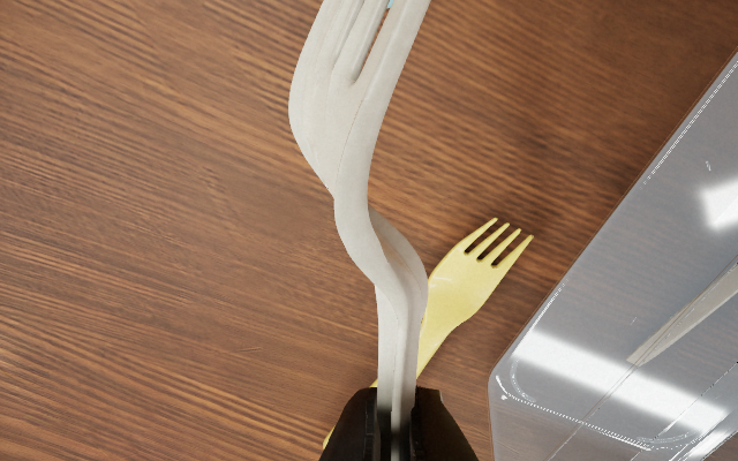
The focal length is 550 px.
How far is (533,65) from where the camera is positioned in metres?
0.177

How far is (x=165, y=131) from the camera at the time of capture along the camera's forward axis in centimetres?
19.7

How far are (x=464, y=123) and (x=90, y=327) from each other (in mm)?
187

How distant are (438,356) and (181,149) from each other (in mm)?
138

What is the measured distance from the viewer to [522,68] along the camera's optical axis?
178 mm

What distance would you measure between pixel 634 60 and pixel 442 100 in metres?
0.062

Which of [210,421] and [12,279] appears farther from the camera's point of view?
[210,421]

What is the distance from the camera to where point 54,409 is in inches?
10.96

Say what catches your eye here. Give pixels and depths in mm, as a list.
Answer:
- white fork (329, 110): 54 mm
- cream yellow fork (446, 295): 222 mm

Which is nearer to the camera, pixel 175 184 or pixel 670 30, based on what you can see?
pixel 670 30

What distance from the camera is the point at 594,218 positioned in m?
0.205

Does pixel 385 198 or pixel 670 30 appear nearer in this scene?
pixel 670 30

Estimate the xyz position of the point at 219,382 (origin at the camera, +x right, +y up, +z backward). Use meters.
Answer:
(-0.071, -0.072, -0.261)

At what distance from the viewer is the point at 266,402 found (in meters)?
0.267

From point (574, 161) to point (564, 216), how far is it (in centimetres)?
2.2

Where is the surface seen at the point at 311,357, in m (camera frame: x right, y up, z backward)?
(-0.026, -0.058, -0.250)

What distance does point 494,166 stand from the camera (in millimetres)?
196

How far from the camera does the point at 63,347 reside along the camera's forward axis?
0.255m
